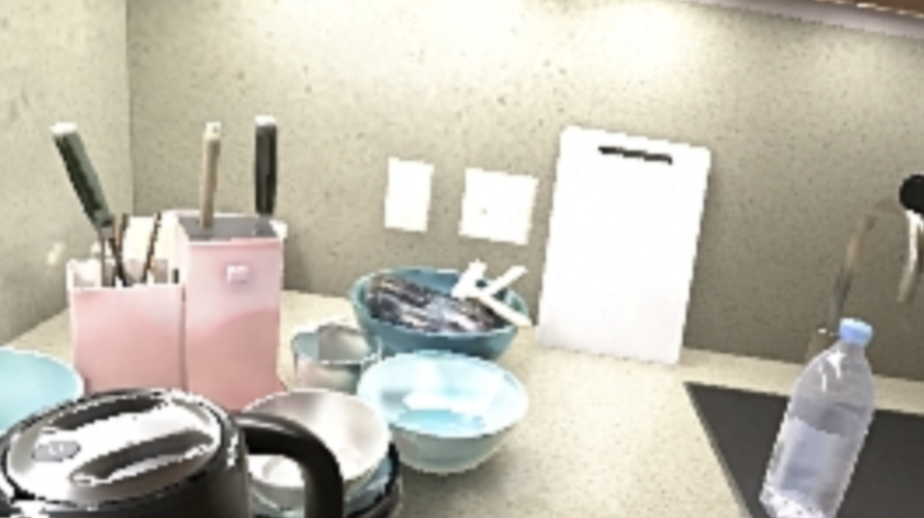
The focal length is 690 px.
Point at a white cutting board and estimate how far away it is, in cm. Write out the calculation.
Location: (656, 225)
Opposite edges: (603, 356), (637, 140)
Span in the image = sqrt((637 - 603)^2 + (356 - 140)^2) = 219 px
Real span: about 36.8 cm
Distance from the camera = focal length * real span / span in the image = 690 * 36.8 / 219 = 115.9 cm
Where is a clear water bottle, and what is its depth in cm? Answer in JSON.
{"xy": [824, 439], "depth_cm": 75.3}
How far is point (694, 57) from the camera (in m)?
1.104
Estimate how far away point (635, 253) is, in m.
1.158
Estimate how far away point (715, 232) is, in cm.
119.9
